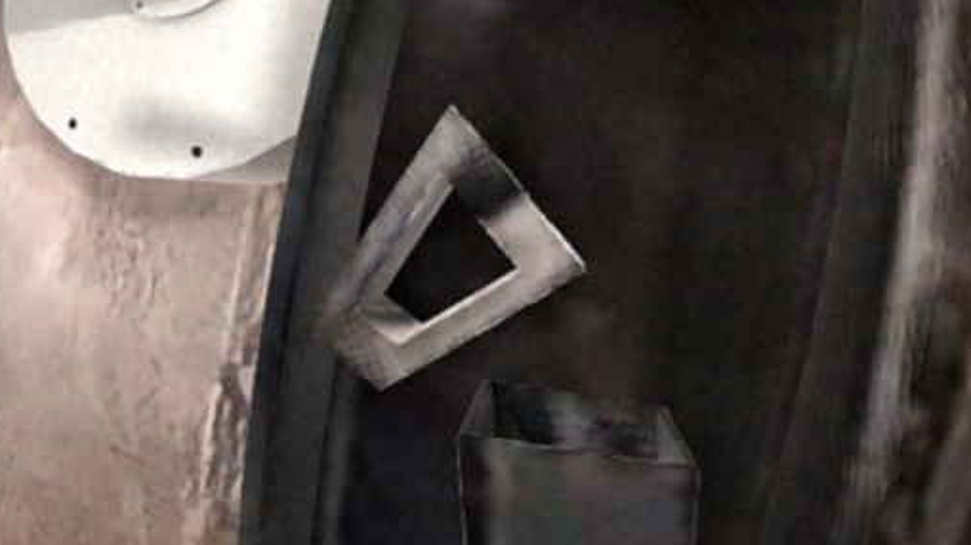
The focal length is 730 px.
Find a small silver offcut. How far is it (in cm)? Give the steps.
Position in the image: (363, 311)
Edges: (322, 346), (520, 185)
Size in the image = sqrt((520 - 322)**2 + (346 - 185)**2) = 255 px
Real size ~ 3.1 cm
Distance from the camera = focal length * real size / size in the image = 730 * 3.1 / 255 = 8.9 cm
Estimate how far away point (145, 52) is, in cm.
63.7
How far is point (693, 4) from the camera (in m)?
0.10
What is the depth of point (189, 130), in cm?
63.7
